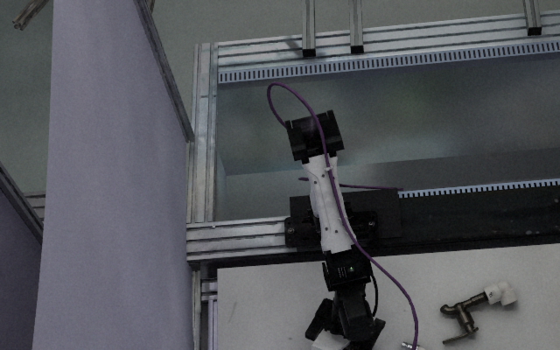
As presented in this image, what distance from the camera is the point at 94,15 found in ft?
5.182

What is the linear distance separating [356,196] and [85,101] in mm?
880

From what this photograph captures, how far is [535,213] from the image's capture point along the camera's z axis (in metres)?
2.126

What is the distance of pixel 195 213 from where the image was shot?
2.221 m

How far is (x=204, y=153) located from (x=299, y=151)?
0.578 metres

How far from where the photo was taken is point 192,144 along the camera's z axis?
7.589 feet

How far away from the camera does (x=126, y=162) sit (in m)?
1.678

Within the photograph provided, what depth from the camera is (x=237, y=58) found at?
2424mm

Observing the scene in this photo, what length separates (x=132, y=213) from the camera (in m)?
1.672

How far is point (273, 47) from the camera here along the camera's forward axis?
7.966ft

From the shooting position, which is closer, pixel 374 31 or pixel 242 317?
pixel 242 317

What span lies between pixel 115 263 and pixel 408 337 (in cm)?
74.3

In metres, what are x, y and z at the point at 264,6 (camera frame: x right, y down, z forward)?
(-0.056, -0.619, 3.698)

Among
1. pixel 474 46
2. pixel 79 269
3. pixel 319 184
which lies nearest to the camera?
pixel 79 269

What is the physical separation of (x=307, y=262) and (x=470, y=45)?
67.1 cm

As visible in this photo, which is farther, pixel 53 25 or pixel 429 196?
pixel 429 196

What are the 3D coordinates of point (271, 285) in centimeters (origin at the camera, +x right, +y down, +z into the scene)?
(-1.7, 23.2, 210.9)

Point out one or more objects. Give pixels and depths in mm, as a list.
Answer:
- white pipe fitting (507,297): 1998 mm
- dark metal water faucet (457,308): 2011 mm
